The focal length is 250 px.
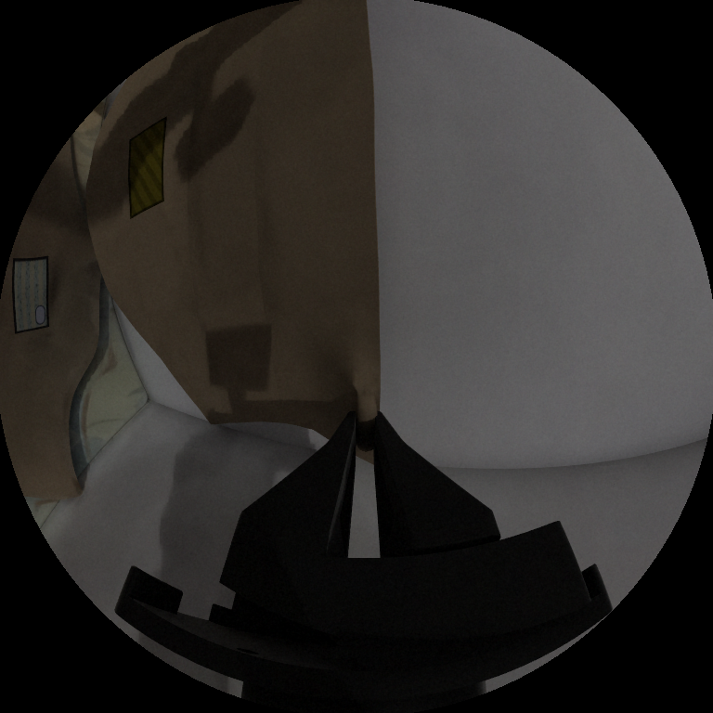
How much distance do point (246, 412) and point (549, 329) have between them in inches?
9.83

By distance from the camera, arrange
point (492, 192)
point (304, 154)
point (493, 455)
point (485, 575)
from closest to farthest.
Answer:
1. point (485, 575)
2. point (304, 154)
3. point (492, 192)
4. point (493, 455)

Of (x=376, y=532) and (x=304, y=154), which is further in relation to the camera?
(x=376, y=532)

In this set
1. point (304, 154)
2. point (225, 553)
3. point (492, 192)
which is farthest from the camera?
point (225, 553)

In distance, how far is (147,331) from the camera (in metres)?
0.182

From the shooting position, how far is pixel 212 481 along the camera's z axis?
21.0 centimetres

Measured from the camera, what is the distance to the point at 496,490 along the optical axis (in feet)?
0.655

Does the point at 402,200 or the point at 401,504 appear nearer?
the point at 401,504

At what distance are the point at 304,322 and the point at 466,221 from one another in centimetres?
11.4

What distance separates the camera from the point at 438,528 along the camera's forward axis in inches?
1.46

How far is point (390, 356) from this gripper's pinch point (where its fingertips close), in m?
0.078

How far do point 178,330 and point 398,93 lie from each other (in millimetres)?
243

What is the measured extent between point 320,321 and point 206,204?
0.113m

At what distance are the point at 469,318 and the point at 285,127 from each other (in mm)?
158

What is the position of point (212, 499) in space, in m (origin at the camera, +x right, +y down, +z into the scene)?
(-0.145, 0.144, 0.191)

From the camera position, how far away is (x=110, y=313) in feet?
0.731

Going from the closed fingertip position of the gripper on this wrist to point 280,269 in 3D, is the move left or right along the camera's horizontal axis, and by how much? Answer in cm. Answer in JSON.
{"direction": "left", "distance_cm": 4.3}

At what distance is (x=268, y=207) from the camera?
10.5cm

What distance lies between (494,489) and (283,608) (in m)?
0.251

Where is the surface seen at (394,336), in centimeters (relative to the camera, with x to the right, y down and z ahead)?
(2.7, -1.4, 17.5)

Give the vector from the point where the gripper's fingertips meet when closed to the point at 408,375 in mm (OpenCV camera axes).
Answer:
(36, -16, 74)

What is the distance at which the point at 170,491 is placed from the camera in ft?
0.615

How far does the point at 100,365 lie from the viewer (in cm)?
21.4

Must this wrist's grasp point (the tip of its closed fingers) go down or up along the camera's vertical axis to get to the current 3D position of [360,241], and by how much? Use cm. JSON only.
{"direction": "up", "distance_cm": 7.6}

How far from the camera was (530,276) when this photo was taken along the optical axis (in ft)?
0.430

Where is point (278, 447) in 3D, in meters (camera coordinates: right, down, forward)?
(-0.088, 0.104, 0.260)

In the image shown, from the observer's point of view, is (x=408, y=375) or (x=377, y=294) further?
(x=408, y=375)
